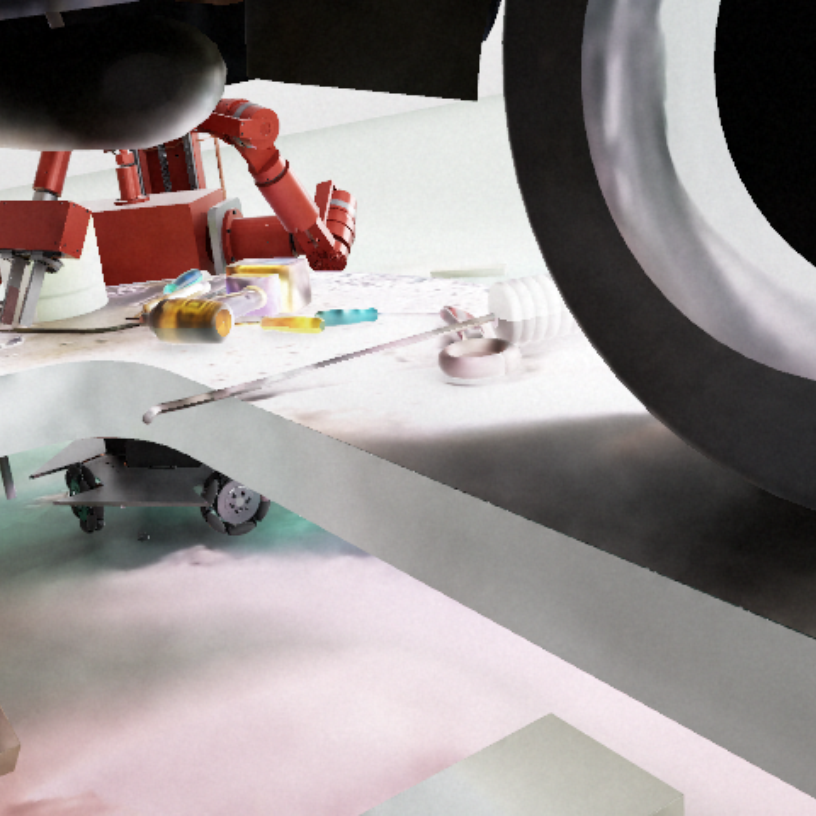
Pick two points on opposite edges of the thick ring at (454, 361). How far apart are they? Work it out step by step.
Physical size ≈ 8.6 cm
Edge pixels: (437, 359), (519, 359)
Apparent size = 519 − 437 = 82 px
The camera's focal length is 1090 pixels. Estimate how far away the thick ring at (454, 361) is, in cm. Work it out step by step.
Distance from the camera = focal length × physical size / apparent size = 1090 × 8.6 / 82 = 114.3 cm
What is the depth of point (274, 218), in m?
1.965
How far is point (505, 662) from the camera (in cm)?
158.5
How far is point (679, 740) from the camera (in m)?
1.370
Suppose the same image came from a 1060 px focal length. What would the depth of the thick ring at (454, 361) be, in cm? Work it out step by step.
Distance from the camera = focal length × physical size / apparent size = 1060 × 8.6 / 82 = 111.2 cm
